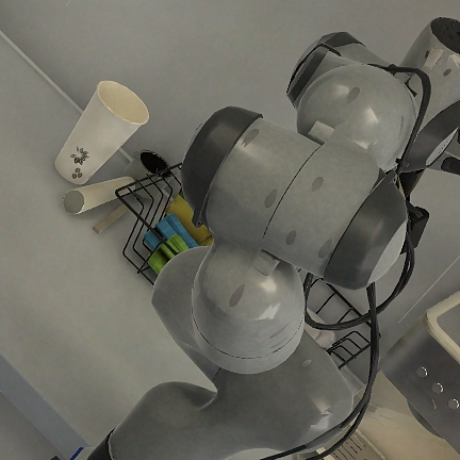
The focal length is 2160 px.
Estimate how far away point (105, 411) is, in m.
2.669
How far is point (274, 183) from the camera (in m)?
1.957
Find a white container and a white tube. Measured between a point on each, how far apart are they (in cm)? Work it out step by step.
White container: pixel (87, 155), depth: about 297.9 cm
White tube: pixel (83, 198), depth: about 293.8 cm
Offset across the image: about 6.0 cm
Depth offset = 297.9 - 293.8 = 4.1 cm
Total distance = sqrt(offset across the image^2 + depth offset^2) = sqrt(6.0^2 + 4.1^2) = 7.3 cm
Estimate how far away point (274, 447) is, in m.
2.264
